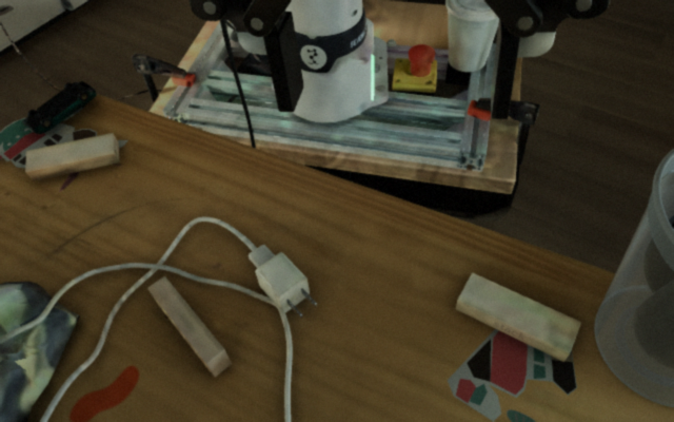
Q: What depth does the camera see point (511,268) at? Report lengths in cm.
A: The distance between the lens and point (511,268) is 39.7 cm.
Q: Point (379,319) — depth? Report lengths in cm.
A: The distance between the lens and point (379,319) is 37.7 cm.
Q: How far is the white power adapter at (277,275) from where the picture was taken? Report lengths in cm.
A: Seen from the camera, the white power adapter at (277,275) lies at a depth of 37.3 cm.
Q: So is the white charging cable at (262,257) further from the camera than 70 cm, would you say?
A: No.
